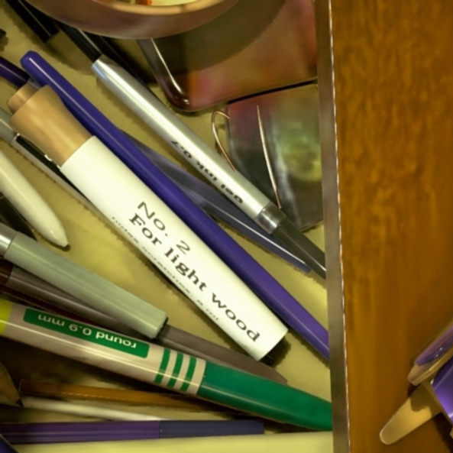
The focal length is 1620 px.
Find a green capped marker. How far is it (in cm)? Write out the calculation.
Location: (42, 325)
Endpoints: (159, 384), (170, 349)
Apparent size = sqrt((170 - 159)^2 + (384 - 349)^2) = 37 px
Physical size: about 1.2 cm
Depth = focal length * physical size / apparent size = 1620 * 1.2 / 37 = 52.5 cm
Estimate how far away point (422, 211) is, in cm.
46.1
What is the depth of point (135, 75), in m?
0.556
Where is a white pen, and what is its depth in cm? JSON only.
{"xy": [21, 201], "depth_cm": 53.8}
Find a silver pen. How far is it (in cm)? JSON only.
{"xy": [130, 92], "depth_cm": 54.5}
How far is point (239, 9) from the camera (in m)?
0.566
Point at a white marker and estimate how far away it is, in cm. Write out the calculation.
Location: (257, 331)
Endpoints: (75, 151), (274, 346)
Apparent size = sqrt((274 - 75)^2 + (346 - 151)^2) = 279 px
Physical size: about 9.2 cm
Depth = focal length * physical size / apparent size = 1620 * 9.2 / 279 = 53.4 cm
